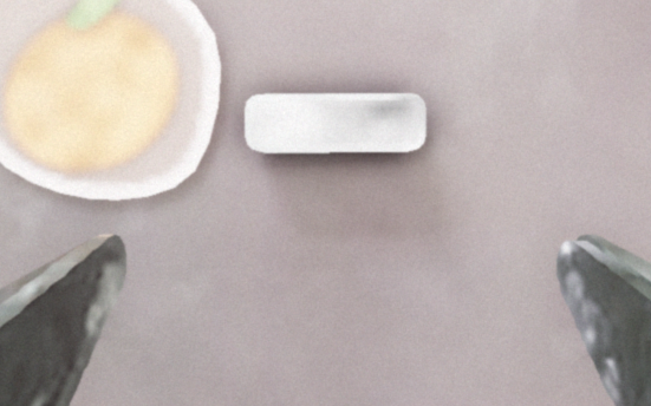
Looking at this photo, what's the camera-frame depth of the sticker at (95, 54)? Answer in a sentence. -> The distance between the lens and the sticker at (95, 54) is 12.3 cm.
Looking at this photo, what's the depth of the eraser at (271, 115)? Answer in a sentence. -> The distance between the lens and the eraser at (271, 115) is 11.2 cm.
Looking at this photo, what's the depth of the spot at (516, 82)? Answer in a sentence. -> The distance between the lens and the spot at (516, 82) is 12.2 cm.
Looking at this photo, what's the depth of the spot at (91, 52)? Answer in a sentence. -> The distance between the lens and the spot at (91, 52) is 12.3 cm.
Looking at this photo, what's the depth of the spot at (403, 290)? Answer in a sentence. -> The distance between the lens and the spot at (403, 290) is 12.6 cm.
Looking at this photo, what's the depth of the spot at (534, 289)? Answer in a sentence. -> The distance between the lens and the spot at (534, 289) is 12.5 cm.
